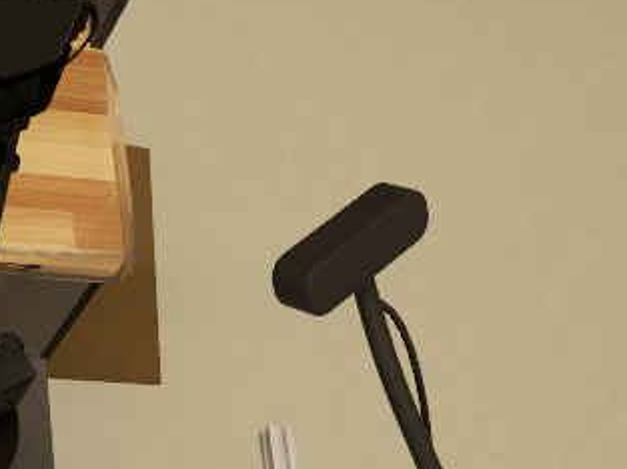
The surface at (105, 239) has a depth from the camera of 105.1 cm.
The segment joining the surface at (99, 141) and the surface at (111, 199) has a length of 5.1 cm.
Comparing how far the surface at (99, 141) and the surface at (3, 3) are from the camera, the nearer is the surface at (3, 3).
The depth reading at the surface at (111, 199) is 107.0 cm.
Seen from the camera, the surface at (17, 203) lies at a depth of 103.3 cm.
